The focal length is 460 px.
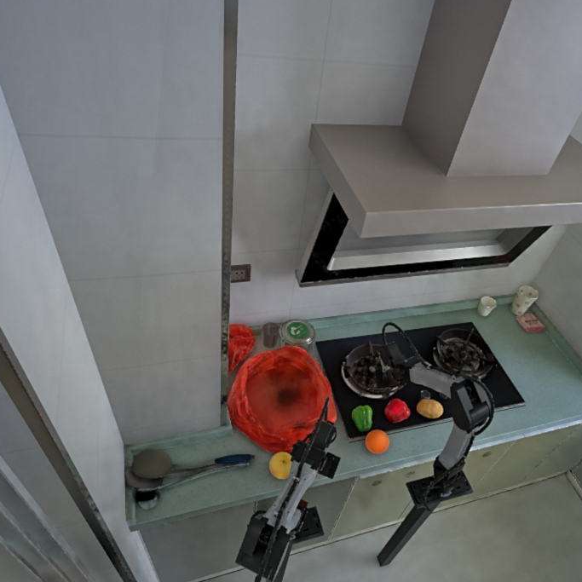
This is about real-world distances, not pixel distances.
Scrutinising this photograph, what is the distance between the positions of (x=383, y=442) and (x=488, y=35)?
1.154m

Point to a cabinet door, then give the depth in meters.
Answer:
(523,452), 1.844 meters

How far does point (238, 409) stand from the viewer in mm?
1524

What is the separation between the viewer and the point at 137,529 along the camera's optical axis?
1313 mm

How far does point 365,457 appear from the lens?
1488 mm

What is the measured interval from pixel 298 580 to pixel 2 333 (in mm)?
1806

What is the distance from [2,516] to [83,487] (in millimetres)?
127

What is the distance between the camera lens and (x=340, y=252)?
61.98 inches

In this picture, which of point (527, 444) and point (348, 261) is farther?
point (527, 444)

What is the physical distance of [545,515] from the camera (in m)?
2.149

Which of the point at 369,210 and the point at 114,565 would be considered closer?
the point at 369,210

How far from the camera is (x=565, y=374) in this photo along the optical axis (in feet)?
6.012

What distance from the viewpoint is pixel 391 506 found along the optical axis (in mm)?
1866

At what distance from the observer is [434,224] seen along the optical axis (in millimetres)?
1078

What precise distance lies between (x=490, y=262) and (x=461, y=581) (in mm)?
1422

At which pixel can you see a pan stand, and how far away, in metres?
(366,350), 1.759 metres

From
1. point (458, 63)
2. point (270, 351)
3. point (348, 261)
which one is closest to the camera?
point (458, 63)

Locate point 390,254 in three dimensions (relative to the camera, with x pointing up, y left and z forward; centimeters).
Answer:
(12.7, -35.6, 160.6)

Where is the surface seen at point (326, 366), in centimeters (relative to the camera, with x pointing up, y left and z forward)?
(-29.4, -14.2, 174.0)
